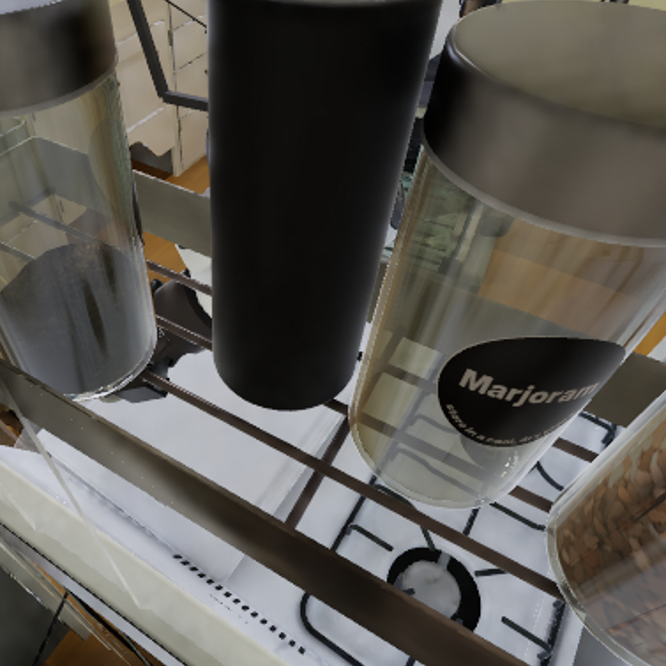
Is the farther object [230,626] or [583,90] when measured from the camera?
[230,626]

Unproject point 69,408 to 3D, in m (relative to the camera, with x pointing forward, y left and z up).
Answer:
(0.111, 0.061, -0.018)

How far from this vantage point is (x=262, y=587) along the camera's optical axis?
55.4cm

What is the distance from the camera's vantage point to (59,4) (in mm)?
72

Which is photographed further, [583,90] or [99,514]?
[99,514]

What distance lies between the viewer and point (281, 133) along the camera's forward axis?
84mm

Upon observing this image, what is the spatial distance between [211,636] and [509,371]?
26.4 centimetres

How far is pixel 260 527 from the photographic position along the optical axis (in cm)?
10.3

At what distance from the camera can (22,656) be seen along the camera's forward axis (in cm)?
106.2

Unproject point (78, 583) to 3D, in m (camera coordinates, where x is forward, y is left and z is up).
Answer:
(0.281, 0.149, -0.147)

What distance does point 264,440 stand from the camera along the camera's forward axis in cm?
13.2

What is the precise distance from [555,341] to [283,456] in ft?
1.831

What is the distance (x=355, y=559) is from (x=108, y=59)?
2.018ft

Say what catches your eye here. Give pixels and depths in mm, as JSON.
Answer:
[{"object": "black cylinder", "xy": [294, 258], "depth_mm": 100}]

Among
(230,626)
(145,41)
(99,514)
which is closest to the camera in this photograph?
(230,626)

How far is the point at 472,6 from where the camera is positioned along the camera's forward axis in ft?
3.698

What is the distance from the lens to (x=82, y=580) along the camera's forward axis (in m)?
0.281

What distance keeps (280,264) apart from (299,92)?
32 millimetres
